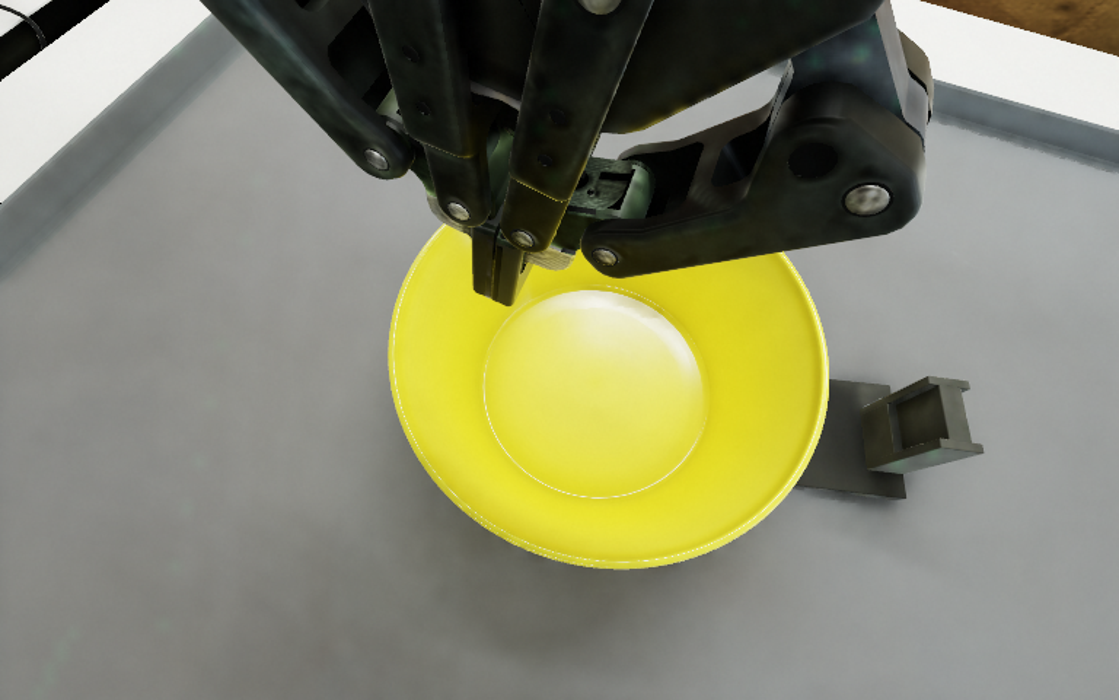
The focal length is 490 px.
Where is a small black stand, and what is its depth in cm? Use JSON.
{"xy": [901, 442], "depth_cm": 22.2}
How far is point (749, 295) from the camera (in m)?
0.231
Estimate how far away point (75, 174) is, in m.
0.290
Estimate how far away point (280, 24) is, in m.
0.081
